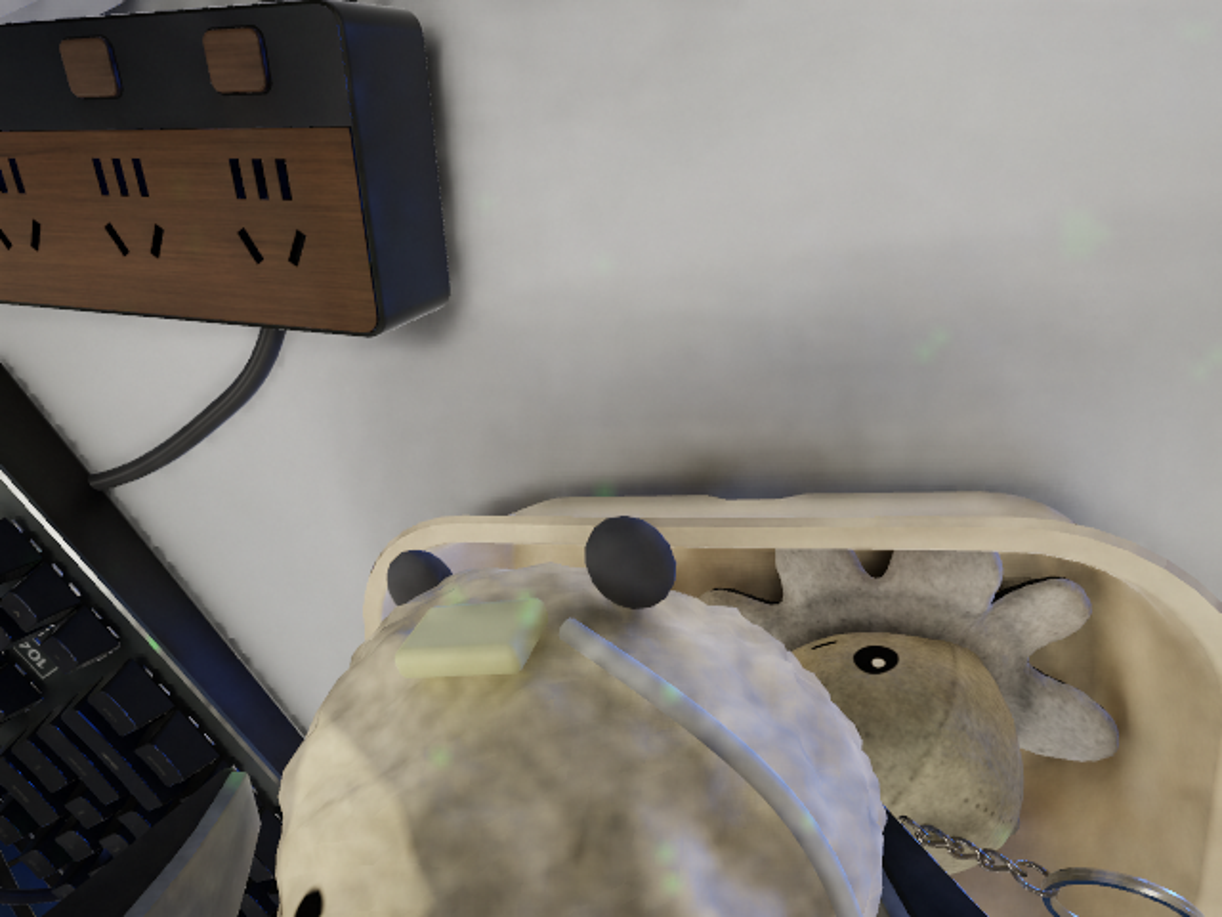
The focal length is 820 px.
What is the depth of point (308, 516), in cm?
27.0
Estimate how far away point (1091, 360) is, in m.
0.169
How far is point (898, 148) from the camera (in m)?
0.166
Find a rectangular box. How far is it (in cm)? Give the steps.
Pixel: (226, 153)
Edges: (225, 6), (225, 324)
Span in pixels = 324 - 6 = 318 px
Actual span ≈ 6.9 cm
Depth = focal length * actual span / span in pixels = 820 * 6.9 / 318 = 17.8 cm
